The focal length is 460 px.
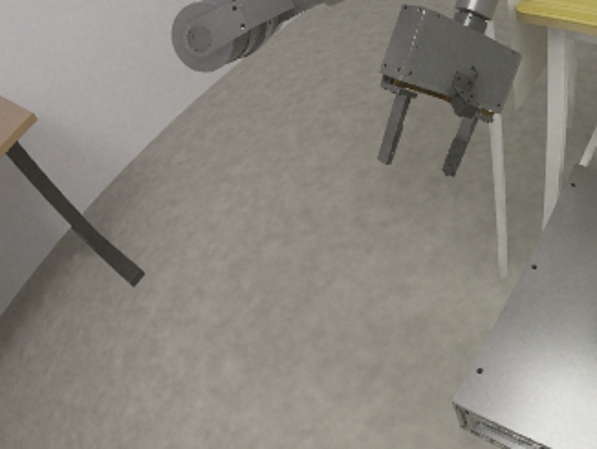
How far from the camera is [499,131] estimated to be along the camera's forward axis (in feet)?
2.523

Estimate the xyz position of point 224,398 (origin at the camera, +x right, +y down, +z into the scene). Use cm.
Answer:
(-22.0, 47.3, 121.7)

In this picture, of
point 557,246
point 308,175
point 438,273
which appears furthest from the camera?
point 308,175

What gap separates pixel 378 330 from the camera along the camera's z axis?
3.844 feet

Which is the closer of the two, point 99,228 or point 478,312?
point 478,312

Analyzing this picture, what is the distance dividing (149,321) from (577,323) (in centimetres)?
131.7

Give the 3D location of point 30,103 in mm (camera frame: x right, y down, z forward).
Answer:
(-1200, -519, 1776)

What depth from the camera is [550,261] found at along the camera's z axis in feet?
2.202

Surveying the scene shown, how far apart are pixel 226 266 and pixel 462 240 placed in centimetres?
76.2

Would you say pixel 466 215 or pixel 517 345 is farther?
pixel 466 215

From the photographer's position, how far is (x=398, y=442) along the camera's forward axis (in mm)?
966

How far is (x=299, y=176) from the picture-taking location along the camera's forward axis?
1676mm

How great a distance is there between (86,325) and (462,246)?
1366mm

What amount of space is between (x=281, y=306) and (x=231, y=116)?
3.692ft

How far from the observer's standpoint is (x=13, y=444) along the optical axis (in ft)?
4.618

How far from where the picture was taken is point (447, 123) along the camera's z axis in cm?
157.9

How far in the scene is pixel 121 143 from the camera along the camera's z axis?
7.159ft

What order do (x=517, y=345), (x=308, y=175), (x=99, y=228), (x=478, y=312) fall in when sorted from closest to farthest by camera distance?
(x=517, y=345)
(x=478, y=312)
(x=308, y=175)
(x=99, y=228)

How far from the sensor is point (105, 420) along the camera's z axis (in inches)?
52.00

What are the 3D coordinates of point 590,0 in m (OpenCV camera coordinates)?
(0.432, -0.359, 0.557)

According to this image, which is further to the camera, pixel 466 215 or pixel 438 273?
pixel 466 215

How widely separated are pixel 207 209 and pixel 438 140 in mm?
889

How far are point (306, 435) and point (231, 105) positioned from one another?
1621 millimetres
